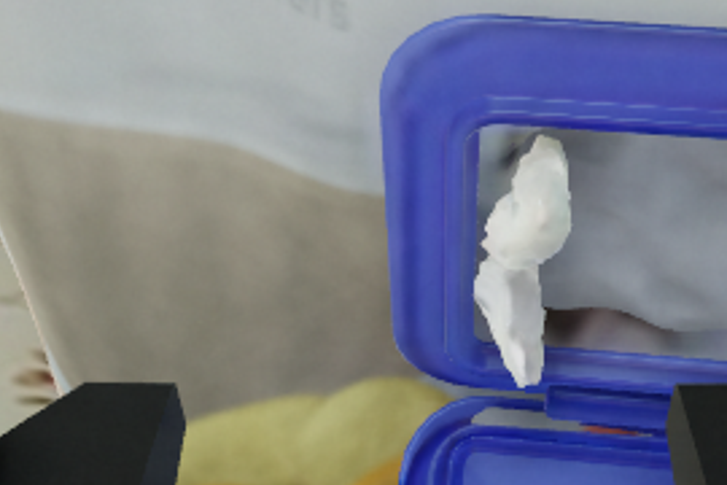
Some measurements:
required lateral move for the spot at pixel (157, 235): Left.
nearest to gripper (the spot at pixel (71, 44) | the white wipe at (515, 265)): The white wipe at (515, 265).
